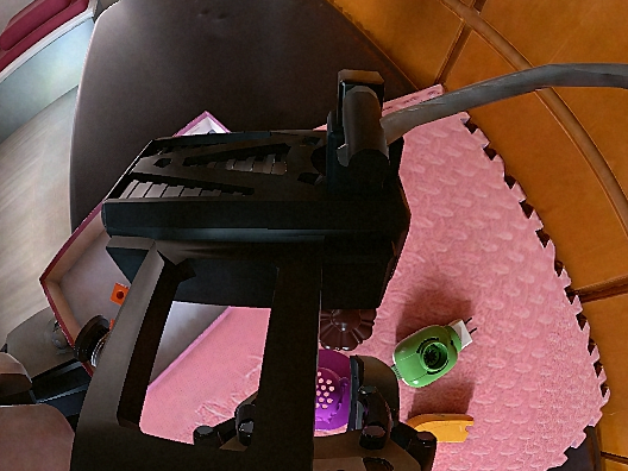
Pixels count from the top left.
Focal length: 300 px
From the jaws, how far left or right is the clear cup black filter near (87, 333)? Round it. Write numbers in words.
Twenty-two centimetres left
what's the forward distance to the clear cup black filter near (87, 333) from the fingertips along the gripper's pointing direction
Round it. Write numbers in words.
Four centimetres
